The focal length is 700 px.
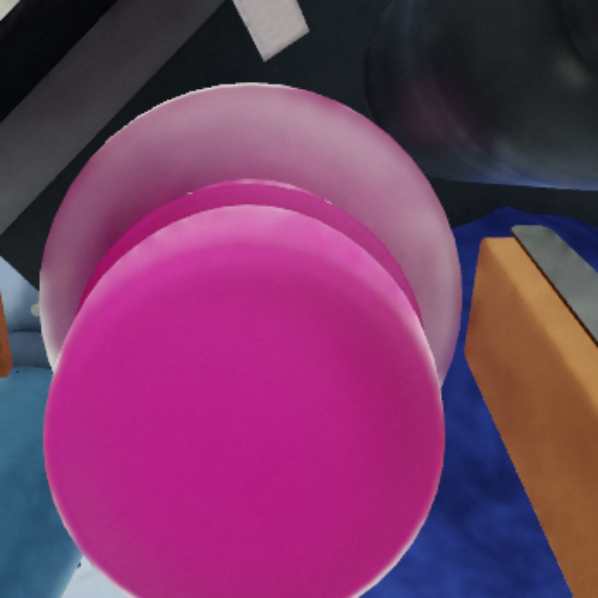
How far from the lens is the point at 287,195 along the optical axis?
0.182ft

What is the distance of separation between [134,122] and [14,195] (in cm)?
10.5

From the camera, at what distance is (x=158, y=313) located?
40mm

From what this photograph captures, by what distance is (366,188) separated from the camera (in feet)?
0.25

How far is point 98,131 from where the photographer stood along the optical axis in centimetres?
18.8

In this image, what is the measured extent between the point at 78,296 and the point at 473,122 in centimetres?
7.0

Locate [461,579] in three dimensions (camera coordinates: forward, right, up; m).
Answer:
(0.189, 0.041, -0.071)

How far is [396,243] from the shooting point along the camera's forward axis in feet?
0.25

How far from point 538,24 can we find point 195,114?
0.05 meters

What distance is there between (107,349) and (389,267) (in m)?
0.03

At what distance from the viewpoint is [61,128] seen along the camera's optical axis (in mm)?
155

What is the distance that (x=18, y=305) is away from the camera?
666mm

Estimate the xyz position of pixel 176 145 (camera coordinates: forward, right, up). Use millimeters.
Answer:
(75, -14, 17)

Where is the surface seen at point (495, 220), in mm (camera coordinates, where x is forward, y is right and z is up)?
(194, 54, 22)

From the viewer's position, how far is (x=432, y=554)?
0.19m

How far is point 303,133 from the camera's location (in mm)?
76
